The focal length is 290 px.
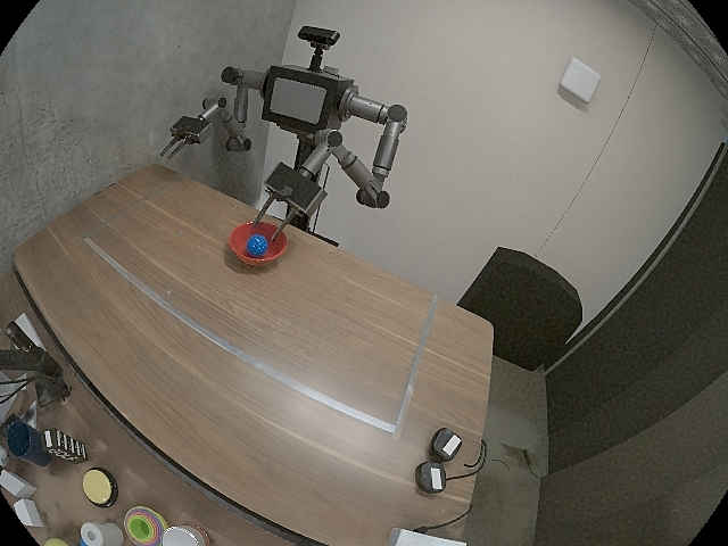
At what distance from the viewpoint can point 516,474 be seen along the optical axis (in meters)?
1.295

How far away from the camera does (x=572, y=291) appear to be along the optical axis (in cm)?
153.1

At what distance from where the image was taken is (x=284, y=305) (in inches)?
27.54

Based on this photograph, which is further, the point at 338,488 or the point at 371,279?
the point at 371,279

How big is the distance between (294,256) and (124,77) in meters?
0.937

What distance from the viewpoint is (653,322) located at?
41.27 inches

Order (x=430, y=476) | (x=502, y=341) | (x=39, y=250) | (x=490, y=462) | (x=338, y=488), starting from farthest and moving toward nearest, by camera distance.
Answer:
(x=502, y=341) > (x=490, y=462) > (x=39, y=250) > (x=430, y=476) > (x=338, y=488)

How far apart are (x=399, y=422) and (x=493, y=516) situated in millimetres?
1296

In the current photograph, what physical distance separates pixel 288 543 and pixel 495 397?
170.4 centimetres

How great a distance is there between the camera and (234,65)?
1094 mm

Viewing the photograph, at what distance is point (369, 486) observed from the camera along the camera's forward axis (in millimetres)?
447

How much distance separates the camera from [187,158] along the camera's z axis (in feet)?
3.836

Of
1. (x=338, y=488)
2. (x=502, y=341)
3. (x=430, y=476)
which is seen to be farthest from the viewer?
(x=502, y=341)

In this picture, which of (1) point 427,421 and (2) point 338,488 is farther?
(1) point 427,421

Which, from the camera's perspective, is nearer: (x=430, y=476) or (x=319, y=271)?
(x=430, y=476)

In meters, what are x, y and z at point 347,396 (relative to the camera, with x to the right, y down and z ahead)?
(-0.035, 0.260, 0.577)

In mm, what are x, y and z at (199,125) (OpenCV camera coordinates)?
(-571, -511, 814)

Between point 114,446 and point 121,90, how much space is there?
110.1cm

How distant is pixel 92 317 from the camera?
476 mm

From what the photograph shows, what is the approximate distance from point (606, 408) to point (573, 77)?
5.824ft

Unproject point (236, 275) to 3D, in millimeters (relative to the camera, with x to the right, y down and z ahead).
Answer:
(-335, 7, 716)

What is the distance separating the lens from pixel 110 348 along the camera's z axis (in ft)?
1.490

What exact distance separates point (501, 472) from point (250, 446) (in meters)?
1.571
